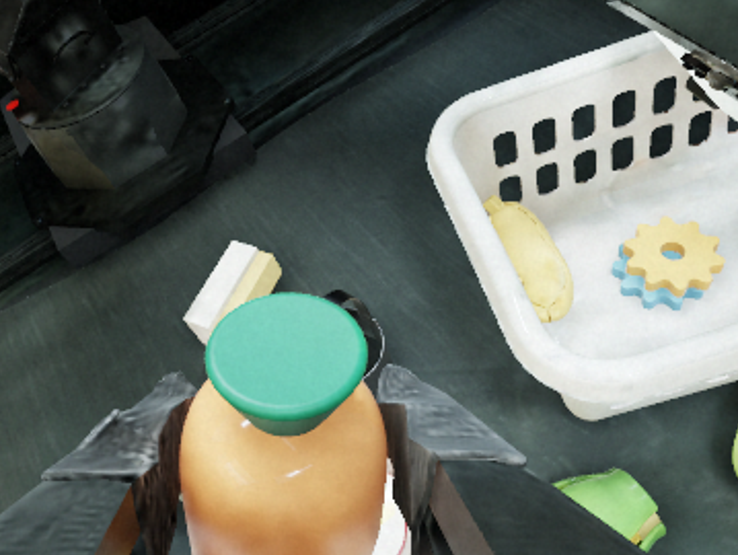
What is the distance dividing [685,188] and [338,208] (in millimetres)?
241

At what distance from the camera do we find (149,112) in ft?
1.71

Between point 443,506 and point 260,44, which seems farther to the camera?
point 260,44

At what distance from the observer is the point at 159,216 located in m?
0.57

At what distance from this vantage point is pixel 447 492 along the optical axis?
9.0 cm

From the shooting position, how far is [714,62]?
0.758 ft

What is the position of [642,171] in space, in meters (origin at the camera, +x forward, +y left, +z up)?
(0.476, -0.181, 0.073)

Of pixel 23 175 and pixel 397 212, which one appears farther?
pixel 23 175

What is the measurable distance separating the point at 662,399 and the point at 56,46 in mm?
471

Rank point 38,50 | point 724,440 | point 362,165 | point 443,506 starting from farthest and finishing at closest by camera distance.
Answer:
point 362,165, point 38,50, point 724,440, point 443,506

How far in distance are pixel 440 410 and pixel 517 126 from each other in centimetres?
35.0

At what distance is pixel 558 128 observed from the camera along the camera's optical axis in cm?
43.2

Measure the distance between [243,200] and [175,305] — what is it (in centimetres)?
10.8

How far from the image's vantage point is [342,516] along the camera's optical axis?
0.314 feet

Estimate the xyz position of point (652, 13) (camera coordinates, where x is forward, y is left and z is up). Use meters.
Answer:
(0.220, -0.089, 0.084)

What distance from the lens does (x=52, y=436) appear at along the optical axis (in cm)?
46.9

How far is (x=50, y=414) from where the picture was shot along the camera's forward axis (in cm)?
48.0
